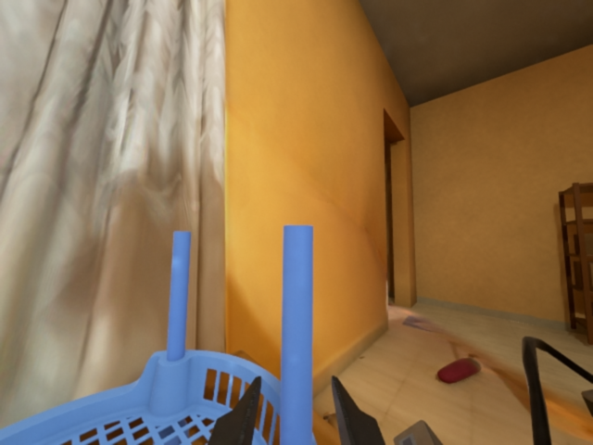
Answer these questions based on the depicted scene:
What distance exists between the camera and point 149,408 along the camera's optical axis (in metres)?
0.261

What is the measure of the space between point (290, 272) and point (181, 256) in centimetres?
20.5

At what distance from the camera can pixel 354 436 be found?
8.4 centimetres

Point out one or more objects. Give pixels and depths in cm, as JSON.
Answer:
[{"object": "blue round basket tray", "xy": [175, 388], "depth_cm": 25.8}, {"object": "blue tube", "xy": [302, 354], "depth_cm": 13.4}]

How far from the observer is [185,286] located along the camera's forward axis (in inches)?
11.15

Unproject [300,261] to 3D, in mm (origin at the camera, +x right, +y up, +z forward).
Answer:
(3, -26, 139)

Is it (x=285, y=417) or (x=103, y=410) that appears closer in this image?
(x=285, y=417)

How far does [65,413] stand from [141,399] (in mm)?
69

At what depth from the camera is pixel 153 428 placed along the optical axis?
0.238m

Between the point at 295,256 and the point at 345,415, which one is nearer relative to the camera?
the point at 345,415

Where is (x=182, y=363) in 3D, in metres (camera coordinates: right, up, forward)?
(-0.142, -0.177, 0.267)

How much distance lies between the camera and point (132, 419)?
250 millimetres

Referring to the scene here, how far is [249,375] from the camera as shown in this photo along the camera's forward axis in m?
0.251

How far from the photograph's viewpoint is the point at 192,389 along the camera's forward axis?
0.892ft

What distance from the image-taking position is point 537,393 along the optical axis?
5.11 inches

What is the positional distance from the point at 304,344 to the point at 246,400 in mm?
44

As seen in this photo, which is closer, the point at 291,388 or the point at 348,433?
the point at 348,433

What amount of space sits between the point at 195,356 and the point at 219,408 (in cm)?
6.7
